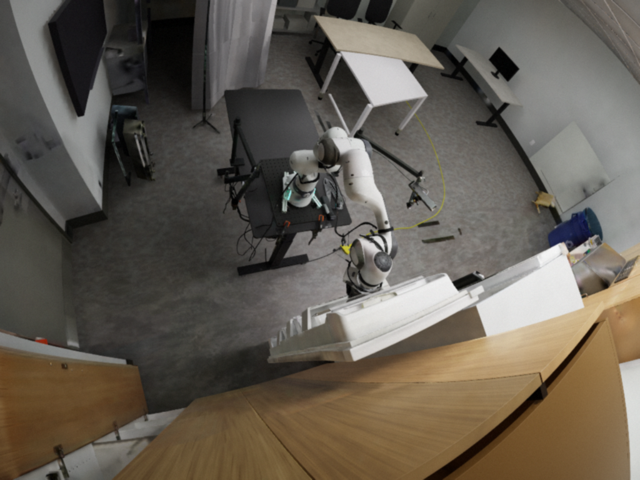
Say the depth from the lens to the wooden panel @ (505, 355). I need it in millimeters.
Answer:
537 mm
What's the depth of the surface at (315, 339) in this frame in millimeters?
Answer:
1079 mm
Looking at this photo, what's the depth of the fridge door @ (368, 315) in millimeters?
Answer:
869 mm
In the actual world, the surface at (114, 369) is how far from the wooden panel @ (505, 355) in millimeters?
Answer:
1858 mm
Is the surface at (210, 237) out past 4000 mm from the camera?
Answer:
Nope
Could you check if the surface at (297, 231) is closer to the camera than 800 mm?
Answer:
Nope
